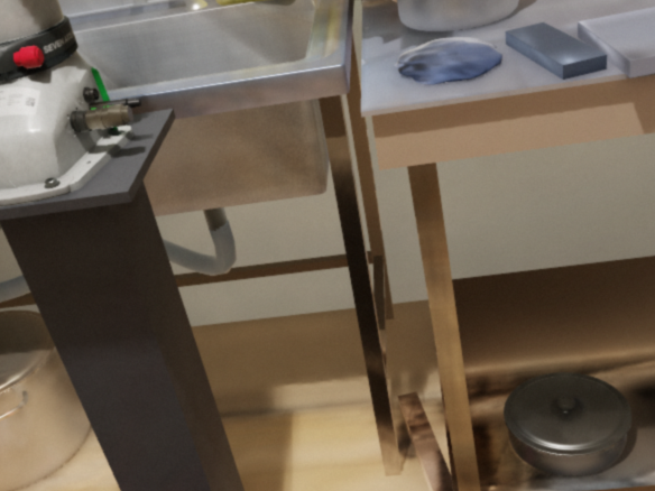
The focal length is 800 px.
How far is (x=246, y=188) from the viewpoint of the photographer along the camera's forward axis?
4.127 ft

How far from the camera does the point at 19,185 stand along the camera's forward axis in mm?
861

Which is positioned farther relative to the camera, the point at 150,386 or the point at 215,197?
the point at 215,197

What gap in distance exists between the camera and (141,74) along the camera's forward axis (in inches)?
62.44

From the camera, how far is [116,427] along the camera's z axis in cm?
106.7

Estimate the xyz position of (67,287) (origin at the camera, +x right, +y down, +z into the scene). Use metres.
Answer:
(-0.309, 0.051, 0.956)

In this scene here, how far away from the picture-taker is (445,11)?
1.078 m

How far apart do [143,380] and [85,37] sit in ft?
2.647

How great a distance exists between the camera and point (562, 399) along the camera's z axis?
135.3cm

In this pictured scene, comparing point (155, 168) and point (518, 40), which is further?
point (155, 168)

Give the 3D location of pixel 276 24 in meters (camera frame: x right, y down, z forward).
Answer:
(-0.095, -0.408, 1.528)

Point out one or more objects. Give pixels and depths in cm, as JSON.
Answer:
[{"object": "steel pot", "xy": [21, 425], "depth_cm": 156.9}, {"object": "blue rag", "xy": [439, 59], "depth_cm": 97.7}, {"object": "metal pot", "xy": [452, 0], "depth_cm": 106.9}]

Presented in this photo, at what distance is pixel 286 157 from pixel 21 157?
0.459 metres

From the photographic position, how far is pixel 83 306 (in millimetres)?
969

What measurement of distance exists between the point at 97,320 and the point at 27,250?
4.59 inches

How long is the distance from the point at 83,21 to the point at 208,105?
63.8cm

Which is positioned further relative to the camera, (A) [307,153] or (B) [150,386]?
(A) [307,153]

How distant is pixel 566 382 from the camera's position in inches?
55.67
